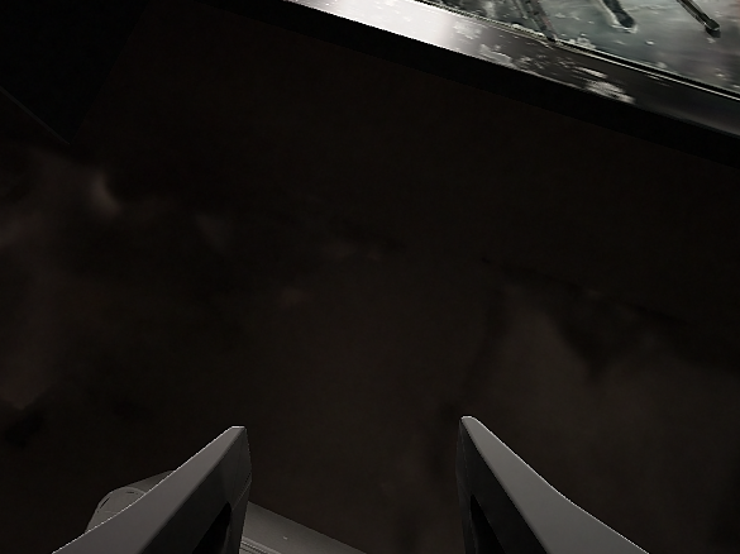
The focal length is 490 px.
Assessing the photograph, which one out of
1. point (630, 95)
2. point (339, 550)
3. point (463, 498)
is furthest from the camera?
point (339, 550)

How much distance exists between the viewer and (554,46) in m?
0.375

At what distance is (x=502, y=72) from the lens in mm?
377

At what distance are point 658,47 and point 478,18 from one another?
137mm

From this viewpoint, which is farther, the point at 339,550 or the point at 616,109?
the point at 339,550

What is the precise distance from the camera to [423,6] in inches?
15.13

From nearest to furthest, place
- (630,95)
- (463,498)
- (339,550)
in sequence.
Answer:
1. (463,498)
2. (630,95)
3. (339,550)

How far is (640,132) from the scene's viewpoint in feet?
1.263

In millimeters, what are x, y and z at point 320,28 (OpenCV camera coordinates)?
(-40, -203, 403)

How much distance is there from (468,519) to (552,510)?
0.032 meters

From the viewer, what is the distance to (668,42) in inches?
14.68

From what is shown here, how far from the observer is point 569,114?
1.294 ft

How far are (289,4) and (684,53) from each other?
306 millimetres

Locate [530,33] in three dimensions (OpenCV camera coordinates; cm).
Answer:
(12.3, -18.7, 37.6)

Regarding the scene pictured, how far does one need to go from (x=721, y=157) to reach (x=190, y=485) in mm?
447

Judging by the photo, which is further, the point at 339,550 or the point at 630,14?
the point at 339,550

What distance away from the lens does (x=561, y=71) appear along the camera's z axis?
370mm

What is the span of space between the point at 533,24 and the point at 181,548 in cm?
41.5

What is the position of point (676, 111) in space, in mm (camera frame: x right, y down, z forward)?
(226, -122, 361)

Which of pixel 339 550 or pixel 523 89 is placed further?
pixel 339 550

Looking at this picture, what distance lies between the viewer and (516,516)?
0.207ft

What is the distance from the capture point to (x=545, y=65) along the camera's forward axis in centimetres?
37.1
